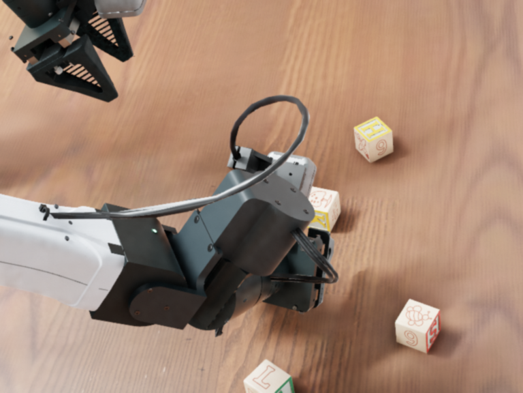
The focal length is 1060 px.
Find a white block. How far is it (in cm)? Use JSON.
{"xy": [422, 329], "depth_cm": 91.5}
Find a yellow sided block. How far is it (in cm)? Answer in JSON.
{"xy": [376, 137], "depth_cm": 109.6}
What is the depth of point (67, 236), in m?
0.728
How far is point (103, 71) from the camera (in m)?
0.991
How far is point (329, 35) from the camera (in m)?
1.279
